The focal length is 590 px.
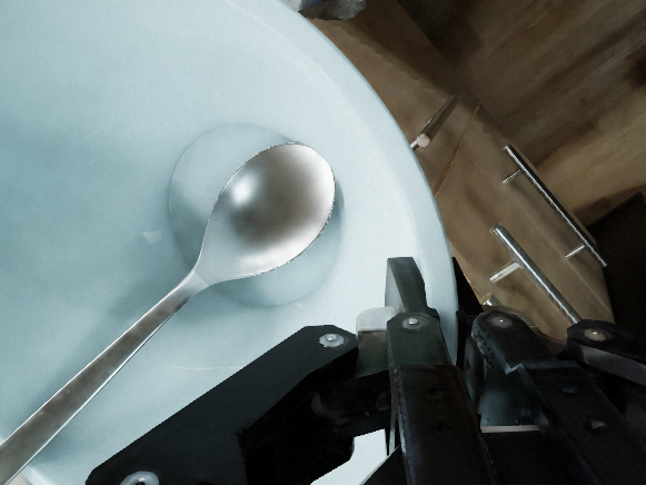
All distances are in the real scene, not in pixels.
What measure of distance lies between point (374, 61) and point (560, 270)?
33.3 centimetres

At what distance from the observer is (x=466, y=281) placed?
15.1cm

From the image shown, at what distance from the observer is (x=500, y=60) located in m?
1.038

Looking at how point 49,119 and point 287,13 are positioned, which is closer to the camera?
point 287,13

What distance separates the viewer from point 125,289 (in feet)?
0.823

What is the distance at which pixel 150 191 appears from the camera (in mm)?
246

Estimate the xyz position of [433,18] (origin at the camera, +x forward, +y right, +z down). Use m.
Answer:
(1.048, 0.198, -0.403)

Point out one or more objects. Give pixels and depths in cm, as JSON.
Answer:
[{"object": "silver spoon", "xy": [274, 217], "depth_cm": 22.8}]

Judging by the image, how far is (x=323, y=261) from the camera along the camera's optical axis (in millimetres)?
234

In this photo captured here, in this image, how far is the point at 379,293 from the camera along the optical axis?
8.32 inches

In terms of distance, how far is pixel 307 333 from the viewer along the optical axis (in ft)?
0.405

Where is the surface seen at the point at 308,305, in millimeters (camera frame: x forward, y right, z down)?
(240, -6, 26)

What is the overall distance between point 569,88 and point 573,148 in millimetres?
108

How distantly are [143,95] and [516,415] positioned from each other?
17.4 cm

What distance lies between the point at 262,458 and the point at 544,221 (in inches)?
29.91

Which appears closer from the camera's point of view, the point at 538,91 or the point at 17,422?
the point at 17,422

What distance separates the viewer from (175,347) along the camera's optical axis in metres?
0.251
